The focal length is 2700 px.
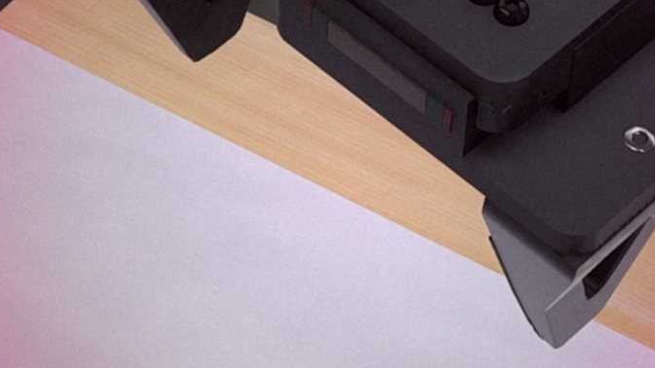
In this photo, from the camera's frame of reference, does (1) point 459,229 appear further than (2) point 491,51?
Yes

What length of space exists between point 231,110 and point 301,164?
33 millimetres

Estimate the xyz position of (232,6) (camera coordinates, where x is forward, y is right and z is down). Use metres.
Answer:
(0.548, -0.019, -0.036)

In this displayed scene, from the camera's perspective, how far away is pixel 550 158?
440 millimetres

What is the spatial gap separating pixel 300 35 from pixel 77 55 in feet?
1.542

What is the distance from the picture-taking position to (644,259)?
91.2 centimetres

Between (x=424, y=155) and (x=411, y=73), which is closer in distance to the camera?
(x=411, y=73)

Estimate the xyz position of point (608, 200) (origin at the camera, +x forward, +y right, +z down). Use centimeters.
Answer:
(43.5, 4.5, 0.3)

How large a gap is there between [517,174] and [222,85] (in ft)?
1.619

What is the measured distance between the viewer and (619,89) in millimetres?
449

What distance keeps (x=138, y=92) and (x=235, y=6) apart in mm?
364

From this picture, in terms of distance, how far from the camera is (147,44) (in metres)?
0.933

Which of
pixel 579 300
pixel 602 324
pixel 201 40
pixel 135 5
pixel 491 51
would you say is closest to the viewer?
pixel 491 51

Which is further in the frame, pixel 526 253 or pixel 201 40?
pixel 201 40

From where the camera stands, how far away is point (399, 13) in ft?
1.414

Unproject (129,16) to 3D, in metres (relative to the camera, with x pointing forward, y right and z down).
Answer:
(0.943, -0.069, -0.058)

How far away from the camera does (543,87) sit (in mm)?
431

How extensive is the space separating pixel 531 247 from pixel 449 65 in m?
0.034

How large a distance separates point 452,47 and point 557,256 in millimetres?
39

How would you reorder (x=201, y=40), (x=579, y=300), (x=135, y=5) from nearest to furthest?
(x=579, y=300)
(x=201, y=40)
(x=135, y=5)

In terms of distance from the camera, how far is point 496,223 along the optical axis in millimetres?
443

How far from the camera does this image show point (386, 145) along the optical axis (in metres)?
0.924

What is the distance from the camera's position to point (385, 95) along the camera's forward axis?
0.445 metres
